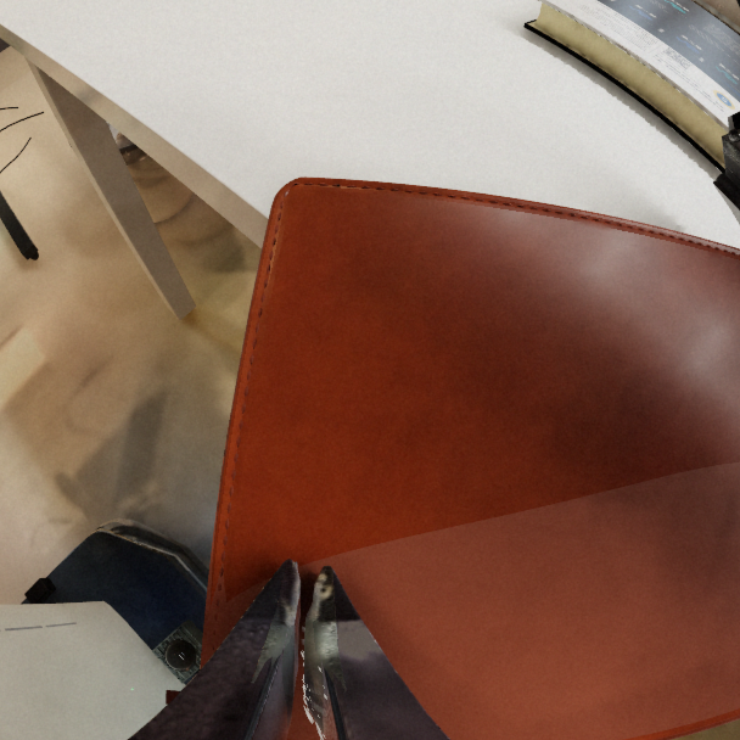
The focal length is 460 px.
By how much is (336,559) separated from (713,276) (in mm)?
130

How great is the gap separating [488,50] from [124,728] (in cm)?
69.0

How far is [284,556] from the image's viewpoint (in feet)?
0.30

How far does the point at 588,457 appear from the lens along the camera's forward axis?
0.10 metres

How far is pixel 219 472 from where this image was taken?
32.44 inches

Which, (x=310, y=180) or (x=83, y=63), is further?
(x=83, y=63)

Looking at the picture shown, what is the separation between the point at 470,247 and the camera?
10.9cm

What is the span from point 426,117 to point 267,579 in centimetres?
16.7

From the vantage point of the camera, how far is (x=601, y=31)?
0.562 feet

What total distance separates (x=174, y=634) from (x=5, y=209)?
1.16 metres

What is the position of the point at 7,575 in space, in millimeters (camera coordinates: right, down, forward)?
(-758, 450, 686)

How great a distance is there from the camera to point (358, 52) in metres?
0.17

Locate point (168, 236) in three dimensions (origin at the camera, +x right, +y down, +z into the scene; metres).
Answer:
(-0.483, -0.322, 0.996)

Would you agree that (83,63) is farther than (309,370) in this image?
Yes

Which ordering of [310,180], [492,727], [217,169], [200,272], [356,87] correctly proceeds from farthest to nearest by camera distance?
[200,272], [356,87], [217,169], [310,180], [492,727]

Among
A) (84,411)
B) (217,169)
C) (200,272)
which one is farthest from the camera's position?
(200,272)

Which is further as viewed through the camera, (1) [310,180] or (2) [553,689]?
(1) [310,180]

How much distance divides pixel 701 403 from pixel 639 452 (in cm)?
2.5

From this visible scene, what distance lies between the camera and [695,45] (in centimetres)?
19.2

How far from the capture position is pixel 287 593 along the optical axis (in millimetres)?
74

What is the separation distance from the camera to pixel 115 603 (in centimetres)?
60.0

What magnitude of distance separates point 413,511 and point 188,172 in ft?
0.48

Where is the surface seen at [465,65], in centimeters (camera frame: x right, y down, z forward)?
(4.8, -14.2, 17.8)
